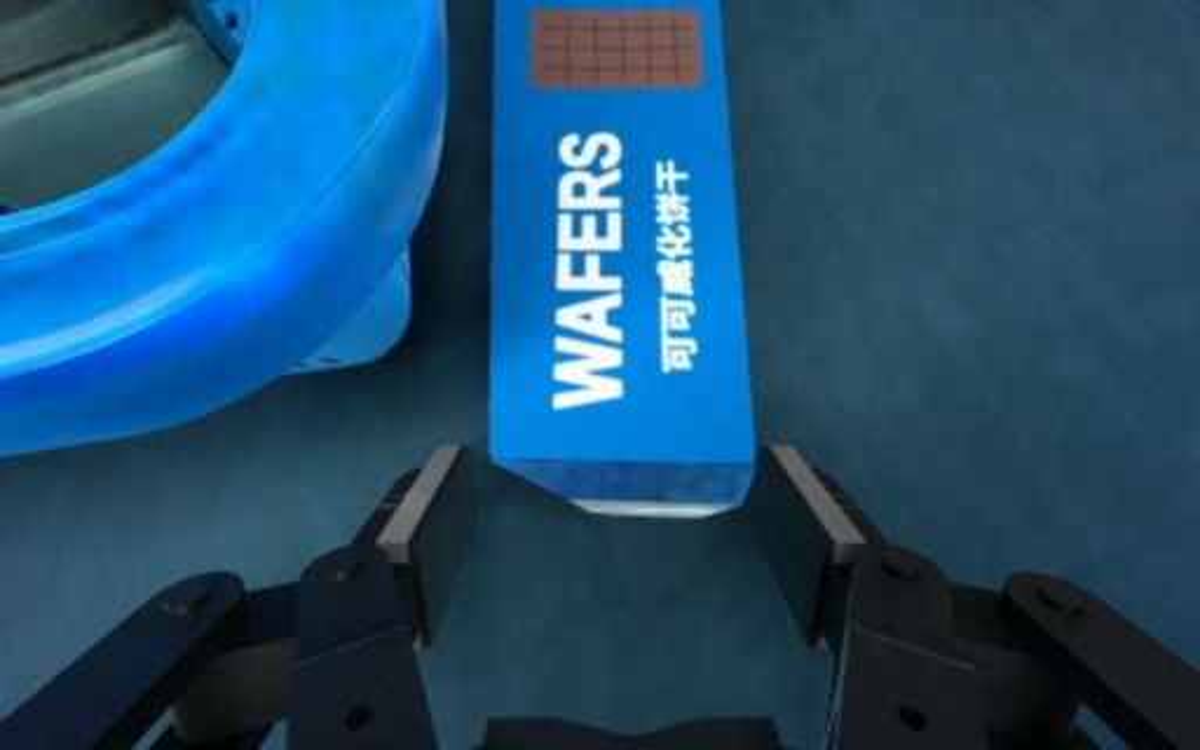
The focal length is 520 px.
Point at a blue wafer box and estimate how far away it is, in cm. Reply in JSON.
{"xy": [589, 380], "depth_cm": 8.9}
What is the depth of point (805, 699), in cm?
12.2
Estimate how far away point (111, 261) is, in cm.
3.8
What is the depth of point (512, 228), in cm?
9.8
